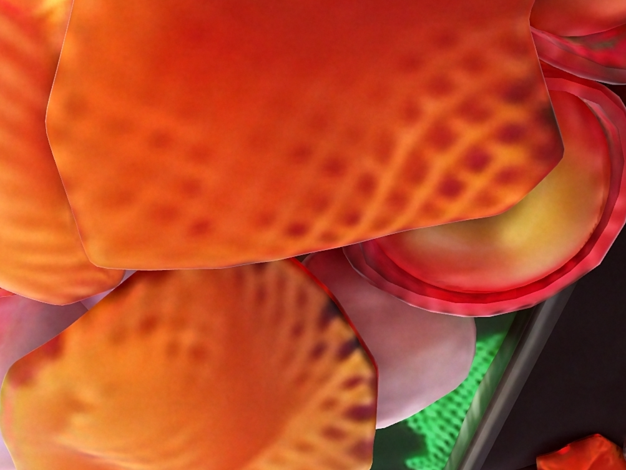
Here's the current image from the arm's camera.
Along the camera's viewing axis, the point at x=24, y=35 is 12.4 centimetres out.
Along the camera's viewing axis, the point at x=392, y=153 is 14.1 centimetres out.
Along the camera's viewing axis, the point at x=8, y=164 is 13.6 centimetres out.
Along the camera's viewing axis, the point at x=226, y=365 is 18.3 centimetres out.
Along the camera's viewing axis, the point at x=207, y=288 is 18.2 centimetres out.
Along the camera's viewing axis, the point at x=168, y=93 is 12.6 centimetres out.
